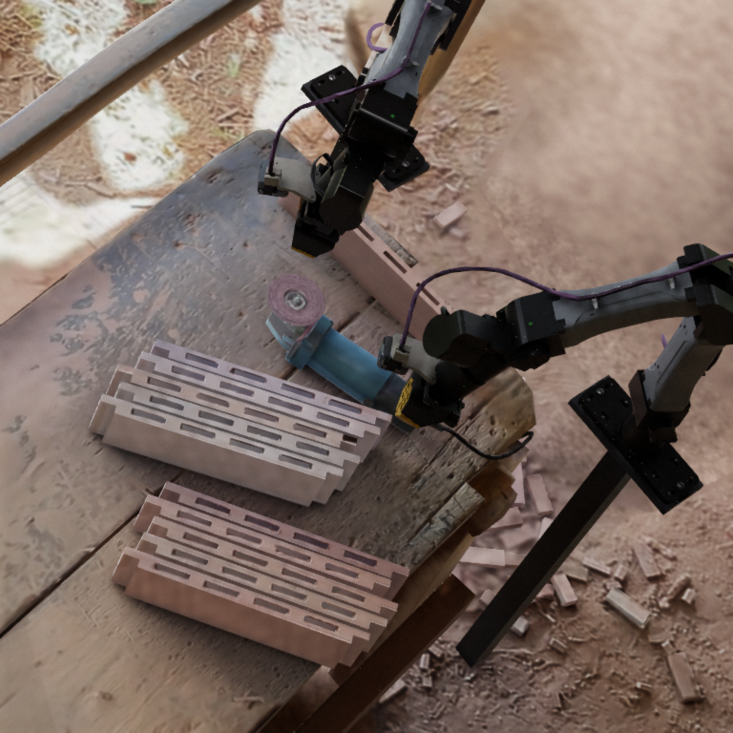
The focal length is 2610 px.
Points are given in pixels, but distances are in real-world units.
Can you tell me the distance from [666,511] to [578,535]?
0.268 meters

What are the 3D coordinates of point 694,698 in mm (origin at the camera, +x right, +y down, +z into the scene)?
(551, 557, 4385)

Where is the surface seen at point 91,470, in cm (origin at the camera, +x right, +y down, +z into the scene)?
(-36.2, 13.6, 343.2)

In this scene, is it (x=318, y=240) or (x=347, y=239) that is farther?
(x=347, y=239)

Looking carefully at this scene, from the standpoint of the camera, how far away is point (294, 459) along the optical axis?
135.34 inches

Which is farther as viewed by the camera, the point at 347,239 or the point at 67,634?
the point at 347,239

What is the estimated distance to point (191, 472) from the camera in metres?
3.474

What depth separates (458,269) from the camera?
11.253ft

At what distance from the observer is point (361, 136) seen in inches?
130.06

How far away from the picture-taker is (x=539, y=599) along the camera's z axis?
14.390ft

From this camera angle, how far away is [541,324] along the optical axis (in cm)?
333.5

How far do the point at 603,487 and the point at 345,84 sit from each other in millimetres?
707

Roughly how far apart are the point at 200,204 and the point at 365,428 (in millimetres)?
441

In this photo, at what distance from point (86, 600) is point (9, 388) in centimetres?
31.9

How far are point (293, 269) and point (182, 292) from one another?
6.79 inches

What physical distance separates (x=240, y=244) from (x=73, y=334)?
0.298 meters

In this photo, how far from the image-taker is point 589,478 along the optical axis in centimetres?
379.6

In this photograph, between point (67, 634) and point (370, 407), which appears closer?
point (67, 634)

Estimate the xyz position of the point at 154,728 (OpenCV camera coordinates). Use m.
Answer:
(-0.266, 0.454, 3.270)

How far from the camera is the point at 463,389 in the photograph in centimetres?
342.4

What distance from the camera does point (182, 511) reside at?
3348 mm
